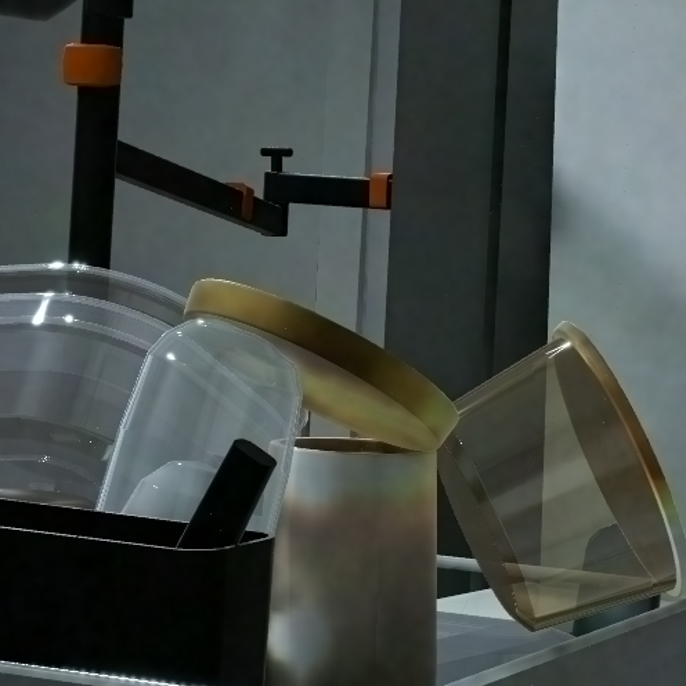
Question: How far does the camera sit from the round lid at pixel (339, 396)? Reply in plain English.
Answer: From the viewpoint of this photo, the round lid at pixel (339, 396) is 0.985 metres away.

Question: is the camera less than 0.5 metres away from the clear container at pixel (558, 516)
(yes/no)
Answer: no

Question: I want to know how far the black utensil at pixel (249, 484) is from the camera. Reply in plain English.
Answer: The camera sees the black utensil at pixel (249, 484) at a depth of 0.842 metres.

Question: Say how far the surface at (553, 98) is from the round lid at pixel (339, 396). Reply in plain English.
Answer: The estimated distance from the round lid at pixel (339, 396) to the surface at (553, 98) is 1.084 metres.

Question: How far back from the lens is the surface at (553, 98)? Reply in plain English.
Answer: The range from the camera to the surface at (553, 98) is 2.040 metres.

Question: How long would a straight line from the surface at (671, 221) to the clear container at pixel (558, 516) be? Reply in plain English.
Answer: The surface at (671, 221) and the clear container at pixel (558, 516) sit about 0.925 metres from each other.

